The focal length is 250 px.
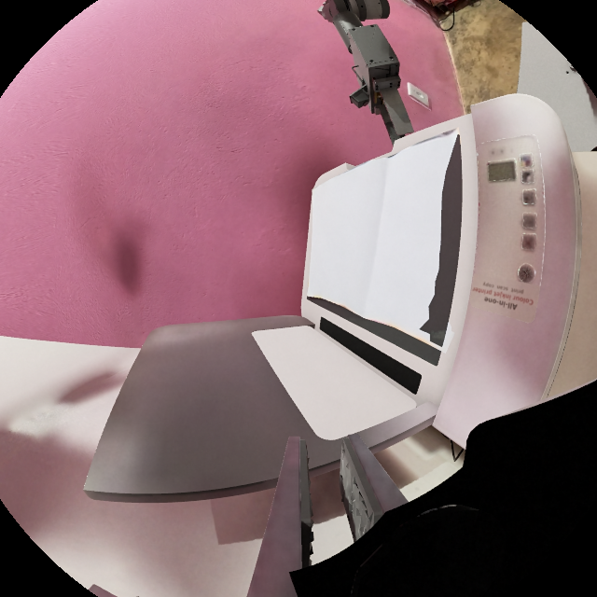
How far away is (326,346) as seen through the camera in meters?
0.34

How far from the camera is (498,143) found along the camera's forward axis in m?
0.12

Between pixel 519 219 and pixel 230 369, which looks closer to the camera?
pixel 519 219

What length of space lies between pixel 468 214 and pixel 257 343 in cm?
29.8

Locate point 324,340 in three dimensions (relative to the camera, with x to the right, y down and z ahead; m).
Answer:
(0.038, 0.061, 0.360)

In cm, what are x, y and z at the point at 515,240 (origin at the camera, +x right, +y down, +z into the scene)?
(14.7, -3.9, 11.9)

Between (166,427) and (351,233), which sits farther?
(351,233)

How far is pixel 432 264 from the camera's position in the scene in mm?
204

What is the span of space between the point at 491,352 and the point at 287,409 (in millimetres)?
168

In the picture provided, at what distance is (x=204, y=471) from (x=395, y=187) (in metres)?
0.31

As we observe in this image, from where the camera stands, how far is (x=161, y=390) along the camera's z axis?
208 millimetres

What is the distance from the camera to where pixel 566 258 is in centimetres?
8.4

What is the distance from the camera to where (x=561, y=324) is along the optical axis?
3.47 inches

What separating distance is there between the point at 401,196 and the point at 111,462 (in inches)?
13.77

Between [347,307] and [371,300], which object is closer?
[371,300]

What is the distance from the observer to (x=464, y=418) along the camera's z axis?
5.89 inches

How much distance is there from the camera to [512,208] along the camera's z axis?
118mm
